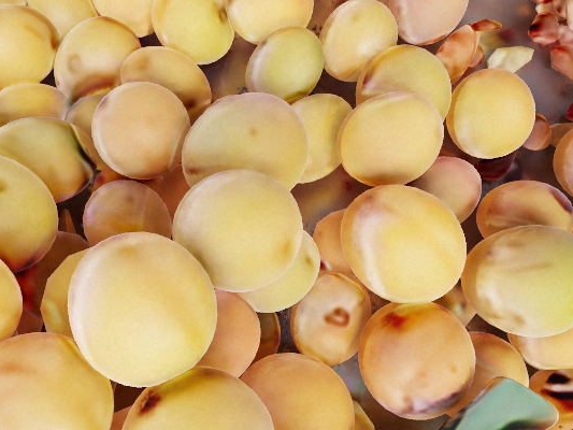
The camera sees the unripe apricot seen at (543, 260) at a depth of 16 centimetres.
From the lens, the ripe orange apricot seen at (421, 366) is about 15 centimetres away.
The camera sees the yellow apricot seen at (152, 130) at a depth of 18 centimetres.
The depth at the point at (89, 206) is 18 centimetres.
Comparing how far the point at (137, 267) and the point at (99, 23) are from the camera, the nearer is the point at (137, 267).
Of the point at (324, 262) and the point at (534, 331), the camera is farther from the point at (324, 262).
The distance from the camera to the point at (473, 295) is 17 centimetres.
